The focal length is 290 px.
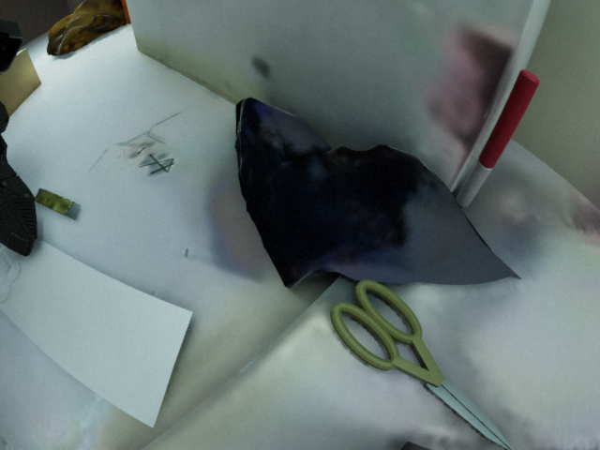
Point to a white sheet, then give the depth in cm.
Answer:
(118, 334), 16.4 cm

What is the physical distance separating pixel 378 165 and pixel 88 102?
0.47 meters

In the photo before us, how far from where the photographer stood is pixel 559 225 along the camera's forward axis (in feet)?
0.62

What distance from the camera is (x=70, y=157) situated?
0.911 ft

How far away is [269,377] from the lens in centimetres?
14.1

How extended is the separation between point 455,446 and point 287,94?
29.1 centimetres

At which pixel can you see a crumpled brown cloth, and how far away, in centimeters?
[71, 37], 52.6 centimeters

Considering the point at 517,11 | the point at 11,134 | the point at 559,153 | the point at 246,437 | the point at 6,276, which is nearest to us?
the point at 517,11

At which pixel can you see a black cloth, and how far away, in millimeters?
[331, 202], 191 millimeters

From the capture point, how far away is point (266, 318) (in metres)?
0.18

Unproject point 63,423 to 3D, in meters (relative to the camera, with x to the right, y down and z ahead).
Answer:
(-0.167, 0.140, 0.122)

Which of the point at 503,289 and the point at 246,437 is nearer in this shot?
the point at 246,437

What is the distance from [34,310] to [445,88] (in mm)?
343

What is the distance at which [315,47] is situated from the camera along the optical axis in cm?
18.7

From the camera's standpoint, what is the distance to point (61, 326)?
0.16 metres

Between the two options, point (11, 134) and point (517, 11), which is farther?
point (11, 134)

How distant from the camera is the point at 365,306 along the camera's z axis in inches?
6.10

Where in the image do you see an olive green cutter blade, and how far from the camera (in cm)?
[54, 204], 22.8 cm

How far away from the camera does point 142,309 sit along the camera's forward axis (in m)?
0.17

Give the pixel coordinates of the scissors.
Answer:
(457, 401)

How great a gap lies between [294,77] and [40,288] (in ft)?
0.94

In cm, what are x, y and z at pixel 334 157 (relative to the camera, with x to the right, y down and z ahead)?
(2.2, -4.5, 18.6)
